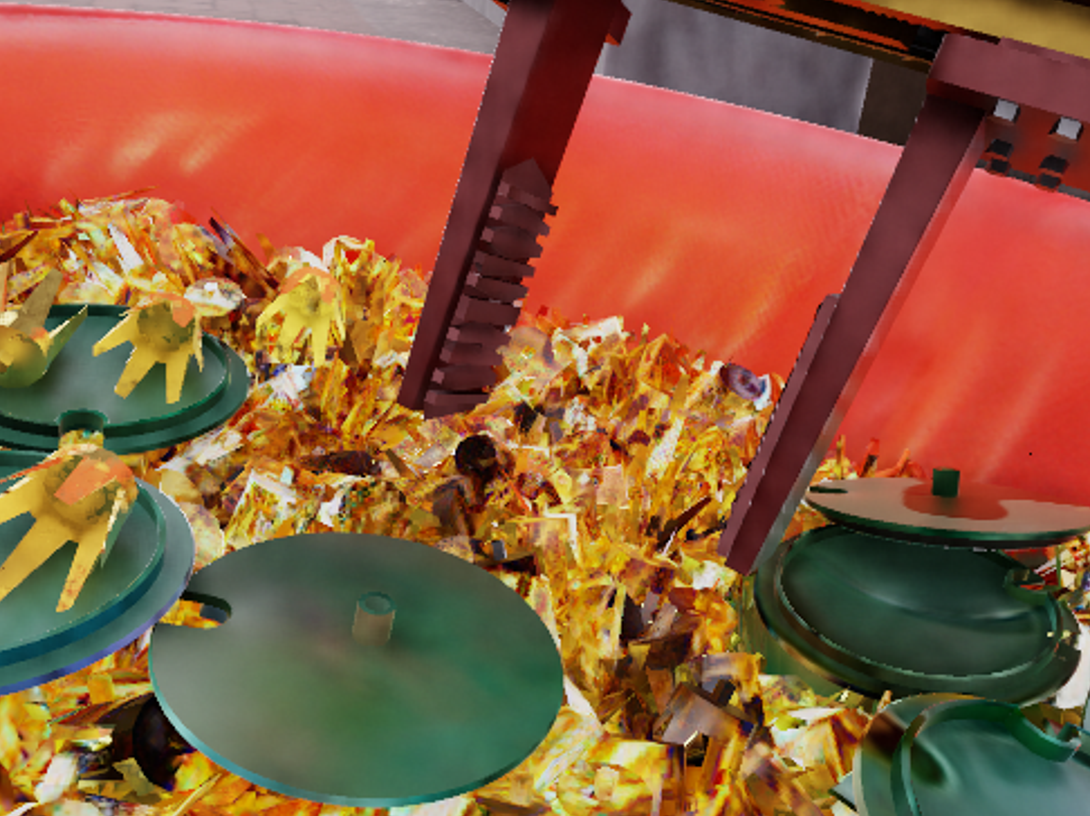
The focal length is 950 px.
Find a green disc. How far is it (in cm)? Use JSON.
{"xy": [342, 648], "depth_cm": 17.6}
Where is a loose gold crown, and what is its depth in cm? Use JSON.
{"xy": [306, 292], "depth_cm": 30.3}
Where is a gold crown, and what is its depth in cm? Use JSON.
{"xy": [5, 350], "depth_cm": 22.8}
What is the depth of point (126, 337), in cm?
25.1
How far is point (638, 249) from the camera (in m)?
0.357
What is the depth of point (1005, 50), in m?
0.121
